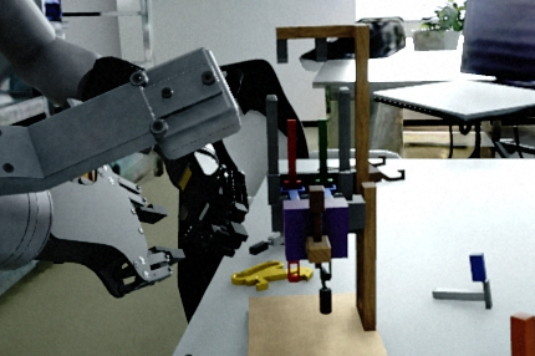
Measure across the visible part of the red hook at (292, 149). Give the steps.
Actual size: about 6.6 cm
Edge pixels: (292, 119), (292, 190)
Size in pixels = 190 - 119 = 71 px
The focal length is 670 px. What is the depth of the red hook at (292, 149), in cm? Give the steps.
Distance from the camera = focal length * actual size / size in pixels = 670 * 6.6 / 71 = 62.3 cm
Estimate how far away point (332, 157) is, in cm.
195.8
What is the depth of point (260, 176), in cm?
179.8
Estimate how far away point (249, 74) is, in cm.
185.6
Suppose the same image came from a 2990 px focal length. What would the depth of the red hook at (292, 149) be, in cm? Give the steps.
Distance from the camera = focal length * actual size / size in pixels = 2990 * 6.6 / 71 = 277.9 cm
